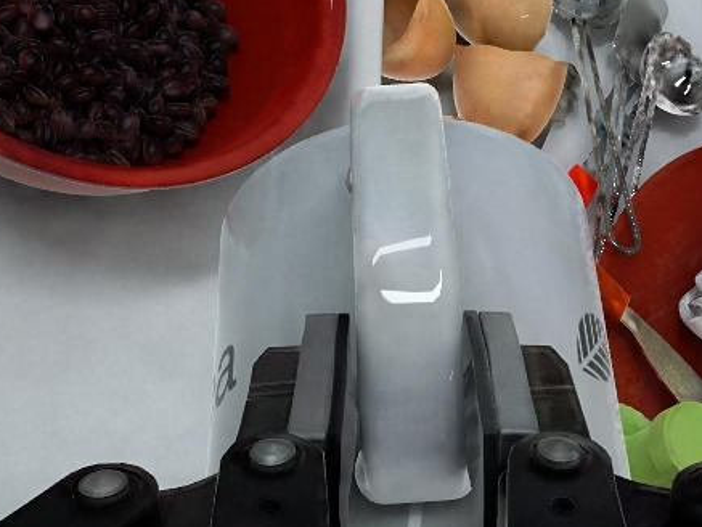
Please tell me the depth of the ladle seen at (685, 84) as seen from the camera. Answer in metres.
0.523 metres, roughly.
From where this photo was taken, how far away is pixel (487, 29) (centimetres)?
Around 45.9 centimetres.
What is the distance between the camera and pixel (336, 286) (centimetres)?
Close to 21.6 centimetres.
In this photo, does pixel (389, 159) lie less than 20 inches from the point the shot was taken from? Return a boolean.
true
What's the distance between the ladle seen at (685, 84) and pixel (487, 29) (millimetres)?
About 115 millimetres apart.
